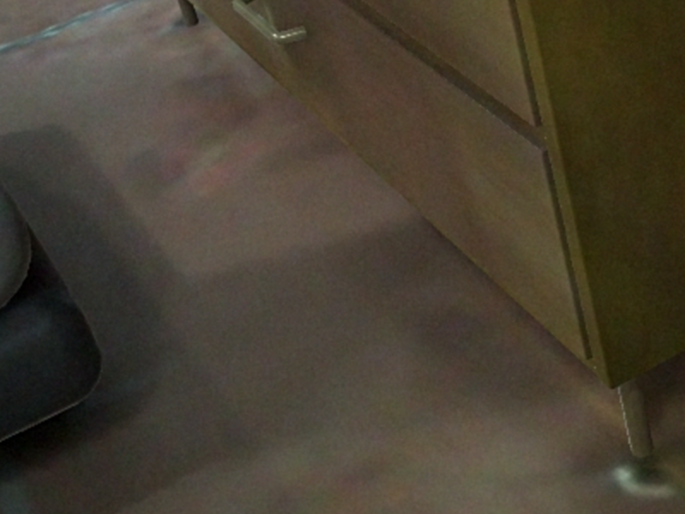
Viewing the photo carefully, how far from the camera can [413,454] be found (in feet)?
3.060

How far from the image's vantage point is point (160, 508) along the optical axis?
37.72 inches

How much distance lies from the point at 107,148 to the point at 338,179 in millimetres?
223

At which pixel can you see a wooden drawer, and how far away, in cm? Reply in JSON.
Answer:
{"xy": [259, 0], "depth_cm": 114.6}

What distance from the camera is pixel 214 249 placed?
3.831 ft

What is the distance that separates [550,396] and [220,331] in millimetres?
241

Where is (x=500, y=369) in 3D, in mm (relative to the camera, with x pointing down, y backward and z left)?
(64, -972, -91)

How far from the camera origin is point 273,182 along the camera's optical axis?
1.221 m

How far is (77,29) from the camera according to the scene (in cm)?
153.9

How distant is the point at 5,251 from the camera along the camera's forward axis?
0.929 m

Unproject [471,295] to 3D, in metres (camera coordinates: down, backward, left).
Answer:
(0.024, -1.040, -0.079)

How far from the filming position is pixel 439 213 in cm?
96.9

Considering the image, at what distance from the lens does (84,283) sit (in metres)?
1.177
